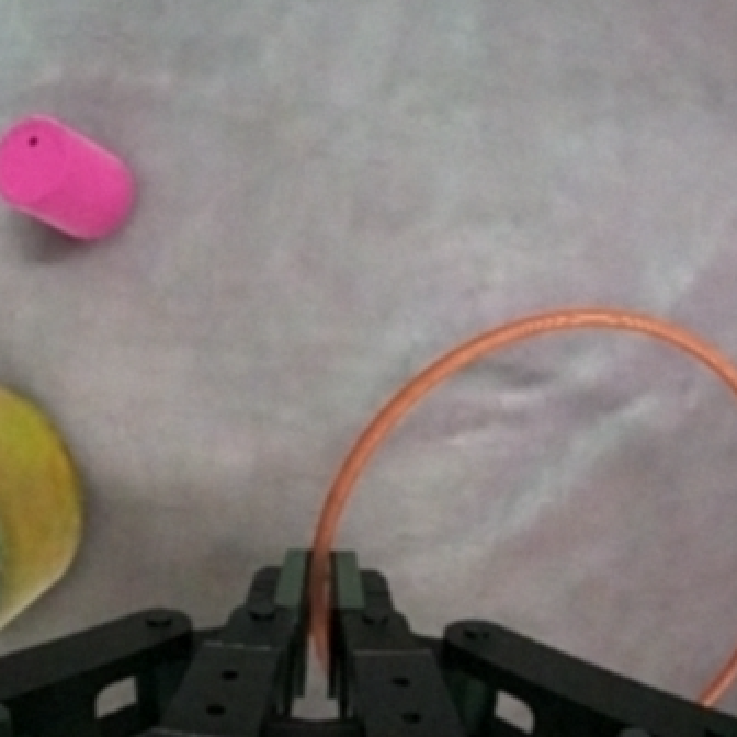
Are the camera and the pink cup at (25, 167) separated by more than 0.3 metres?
no
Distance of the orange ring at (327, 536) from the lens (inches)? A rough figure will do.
6
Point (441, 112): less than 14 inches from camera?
yes
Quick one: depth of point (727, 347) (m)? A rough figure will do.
0.21
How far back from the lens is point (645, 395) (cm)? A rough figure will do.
21
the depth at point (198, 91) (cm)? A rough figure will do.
20
